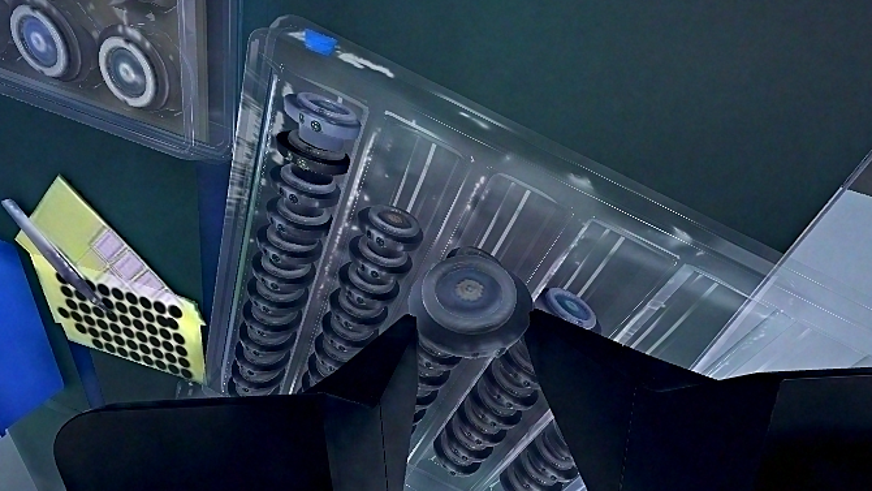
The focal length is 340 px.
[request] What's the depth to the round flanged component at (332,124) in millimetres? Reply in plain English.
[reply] Seen from the camera, the round flanged component at (332,124) lies at a depth of 162 millimetres.
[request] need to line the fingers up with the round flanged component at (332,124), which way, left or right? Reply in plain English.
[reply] In the photo, the round flanged component at (332,124) is found to the left of the gripper.
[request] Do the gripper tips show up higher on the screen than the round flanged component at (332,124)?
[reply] No.
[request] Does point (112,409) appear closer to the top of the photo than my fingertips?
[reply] No.
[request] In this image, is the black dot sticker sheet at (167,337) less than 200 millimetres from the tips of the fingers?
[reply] No.
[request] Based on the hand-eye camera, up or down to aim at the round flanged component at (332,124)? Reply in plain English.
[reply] In the gripper's camera frame, the direction toward the round flanged component at (332,124) is up.
